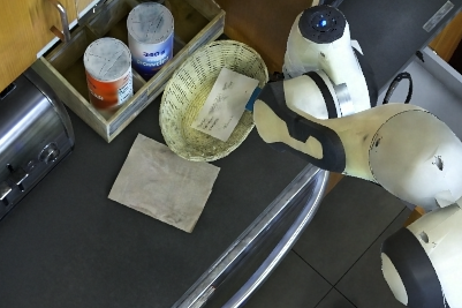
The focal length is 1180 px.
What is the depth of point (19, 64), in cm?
155.5
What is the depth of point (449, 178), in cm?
139.1
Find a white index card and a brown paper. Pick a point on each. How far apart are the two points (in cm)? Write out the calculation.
White index card: pixel (211, 122), depth ~ 206.6 cm
Brown paper: pixel (157, 196), depth ~ 202.2 cm
Offset in the image plane ~ 15.6 cm
Depth offset = 206.6 - 202.2 = 4.4 cm
Distance = sqrt(offset in the image plane**2 + depth offset**2) = sqrt(15.6**2 + 4.4**2) = 16.2 cm
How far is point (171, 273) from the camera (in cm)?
198.4
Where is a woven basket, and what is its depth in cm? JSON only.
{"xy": [188, 142], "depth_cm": 206.4}
